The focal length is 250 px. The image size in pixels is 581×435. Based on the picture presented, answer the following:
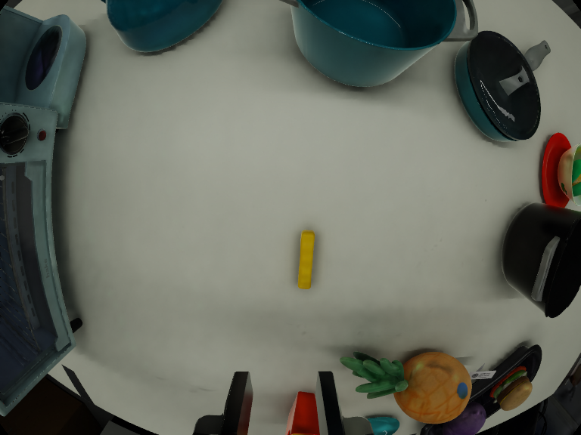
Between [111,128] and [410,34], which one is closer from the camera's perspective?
[410,34]

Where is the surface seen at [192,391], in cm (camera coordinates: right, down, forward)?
(-13.6, 24.1, 26.1)

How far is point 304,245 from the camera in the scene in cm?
19.9

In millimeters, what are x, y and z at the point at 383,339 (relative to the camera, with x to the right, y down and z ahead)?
(100, 132, 231)

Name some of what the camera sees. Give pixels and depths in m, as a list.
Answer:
- black saucepan (531, 263): 0.151 m
- yellow toy potato fry (307, 239): 0.198 m
- orange plush pineapple (424, 399): 0.171 m
- cream bowl (562, 171): 0.161 m

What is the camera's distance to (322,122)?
0.627 ft

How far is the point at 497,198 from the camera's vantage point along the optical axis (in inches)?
7.70

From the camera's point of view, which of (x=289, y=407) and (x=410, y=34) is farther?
(x=289, y=407)

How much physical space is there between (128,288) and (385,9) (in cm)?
39.9

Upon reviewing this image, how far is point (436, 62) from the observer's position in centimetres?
17.3

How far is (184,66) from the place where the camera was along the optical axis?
0.602ft

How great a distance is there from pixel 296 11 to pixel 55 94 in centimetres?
25.5

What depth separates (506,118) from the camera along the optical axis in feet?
0.475

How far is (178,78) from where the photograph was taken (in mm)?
186

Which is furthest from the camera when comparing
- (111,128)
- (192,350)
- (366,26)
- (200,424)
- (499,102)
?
(192,350)

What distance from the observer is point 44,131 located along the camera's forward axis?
15.0cm

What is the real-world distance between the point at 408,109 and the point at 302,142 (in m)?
0.100

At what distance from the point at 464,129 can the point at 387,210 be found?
0.116 metres
